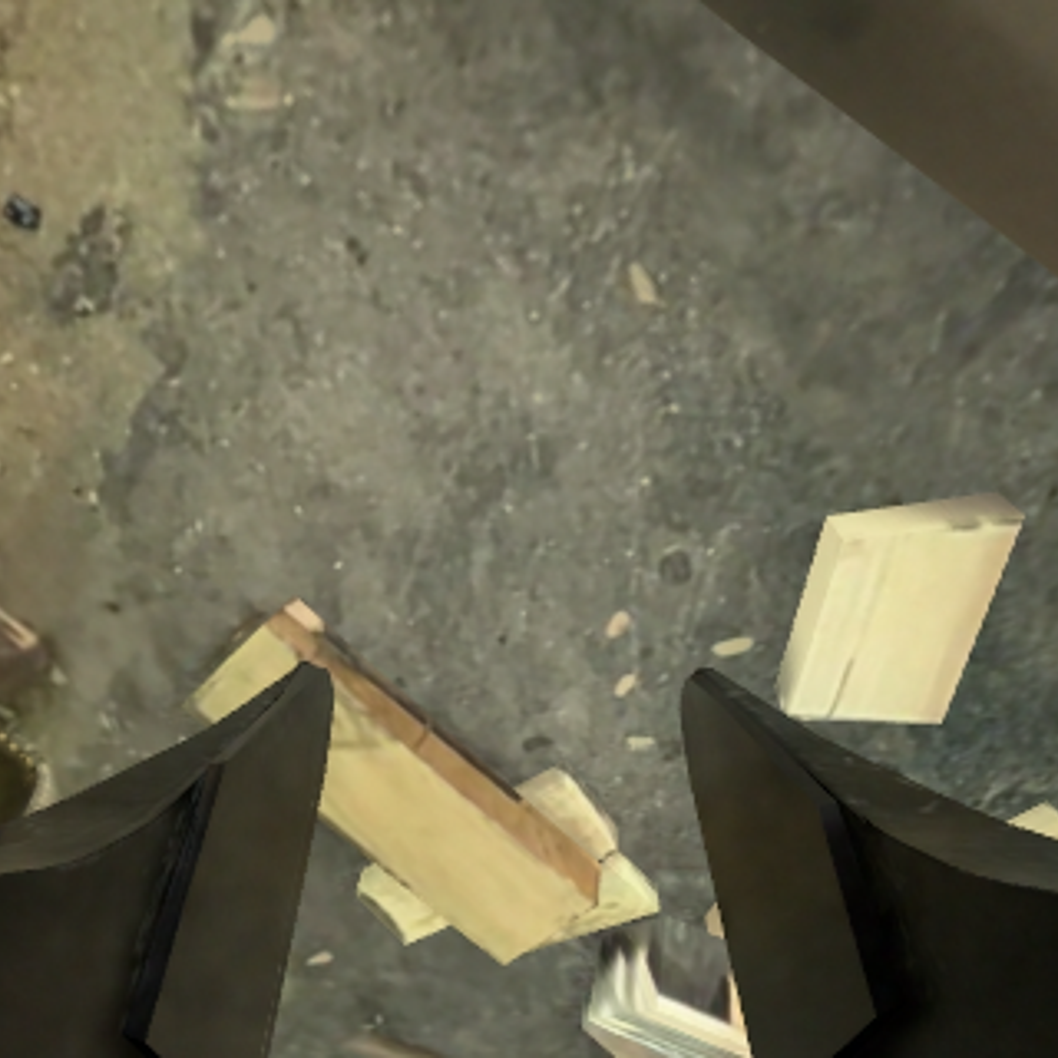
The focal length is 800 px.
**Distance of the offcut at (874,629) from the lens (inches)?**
6.7in

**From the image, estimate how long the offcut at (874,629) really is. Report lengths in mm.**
52mm

